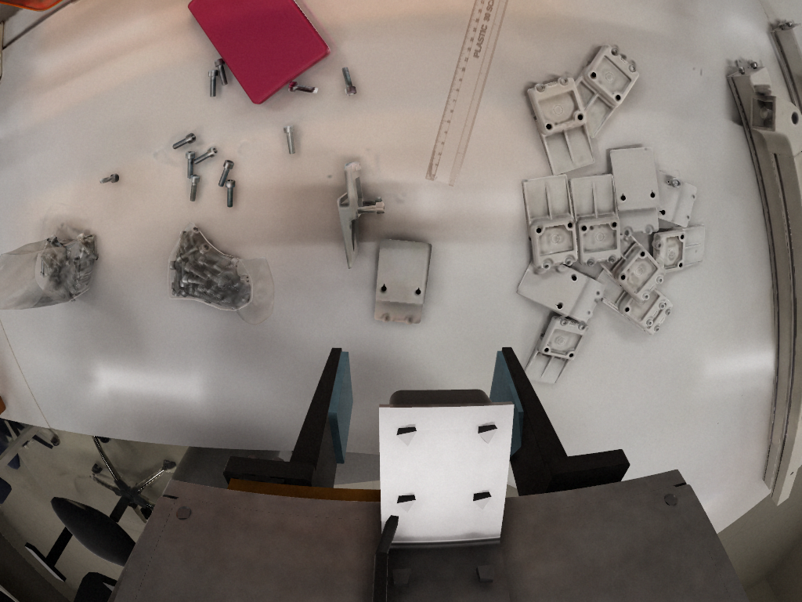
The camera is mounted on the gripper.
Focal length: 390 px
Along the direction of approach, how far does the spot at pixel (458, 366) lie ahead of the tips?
Roughly 200 millimetres ahead of the tips.
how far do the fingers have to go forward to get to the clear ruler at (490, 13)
Roughly 226 millimetres ahead of the tips.
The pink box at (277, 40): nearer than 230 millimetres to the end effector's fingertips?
No
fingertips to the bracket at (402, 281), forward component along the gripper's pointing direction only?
Roughly 193 millimetres ahead of the tips.
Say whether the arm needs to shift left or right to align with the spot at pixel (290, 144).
For the spot at pixel (290, 144), it's left.
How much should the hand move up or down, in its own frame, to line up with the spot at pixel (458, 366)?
The up/down move of the end effector in its own frame that lines it up with the spot at pixel (458, 366) is 146 millimetres down.
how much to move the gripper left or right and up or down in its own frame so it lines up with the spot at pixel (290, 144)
To center the spot at pixel (290, 144) on the tool axis, the gripper moves 107 millimetres left and 84 millimetres up.
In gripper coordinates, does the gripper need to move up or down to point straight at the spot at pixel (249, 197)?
In the gripper's own frame, pointing straight at the spot at pixel (249, 197) requires the gripper to move up.
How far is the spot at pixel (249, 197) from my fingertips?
The spot at pixel (249, 197) is 266 millimetres away.
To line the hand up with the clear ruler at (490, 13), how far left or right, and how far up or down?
Move the gripper 70 millimetres right and 206 millimetres up.
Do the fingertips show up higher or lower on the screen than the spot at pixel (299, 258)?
In the camera image, the fingertips appear lower than the spot at pixel (299, 258).
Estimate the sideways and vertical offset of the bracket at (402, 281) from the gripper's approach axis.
To line the gripper up with the bracket at (402, 281) in its own frame, it should move 8 millimetres left and 42 millimetres down.
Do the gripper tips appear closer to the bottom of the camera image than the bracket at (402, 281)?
Yes.
